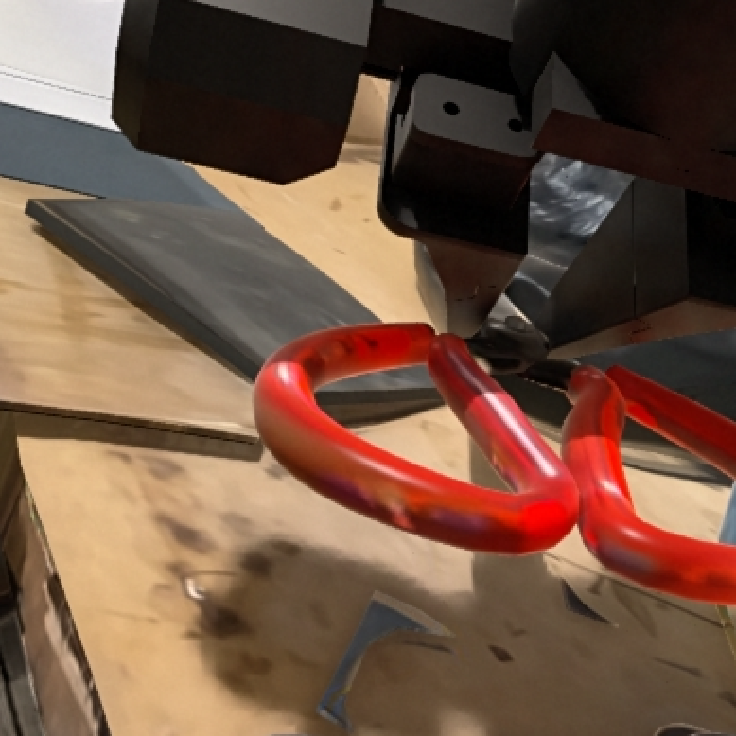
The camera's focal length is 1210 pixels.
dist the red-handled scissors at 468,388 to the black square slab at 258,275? 8 inches
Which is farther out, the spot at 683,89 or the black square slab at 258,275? the black square slab at 258,275
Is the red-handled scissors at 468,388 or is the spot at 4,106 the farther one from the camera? the spot at 4,106
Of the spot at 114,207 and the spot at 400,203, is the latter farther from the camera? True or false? false
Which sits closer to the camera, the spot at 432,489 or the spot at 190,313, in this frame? the spot at 432,489
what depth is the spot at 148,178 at 19 inches
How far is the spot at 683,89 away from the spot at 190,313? 8 inches
